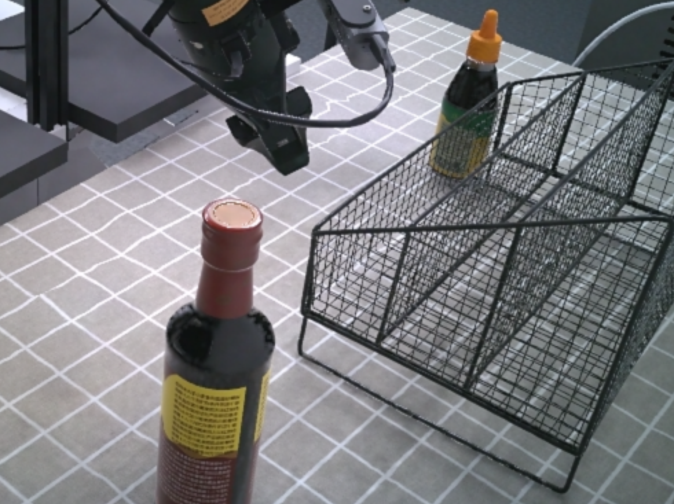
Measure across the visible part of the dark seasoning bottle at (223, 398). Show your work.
Real size ≈ 6.1 cm
Endpoints: (161, 394), (266, 401)
Apparent size = √((266 - 161)² + (401 - 394)²) = 105 px
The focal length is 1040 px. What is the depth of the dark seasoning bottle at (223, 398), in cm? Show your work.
Distance from the camera = focal length × real size / apparent size = 1040 × 6.1 / 105 = 60.4 cm
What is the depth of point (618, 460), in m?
0.765
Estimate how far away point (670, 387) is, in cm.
83.7
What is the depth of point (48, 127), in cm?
105.0
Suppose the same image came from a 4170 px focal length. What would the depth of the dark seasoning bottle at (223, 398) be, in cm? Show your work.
Distance from the camera = focal length × real size / apparent size = 4170 × 6.1 / 105 = 242.3 cm
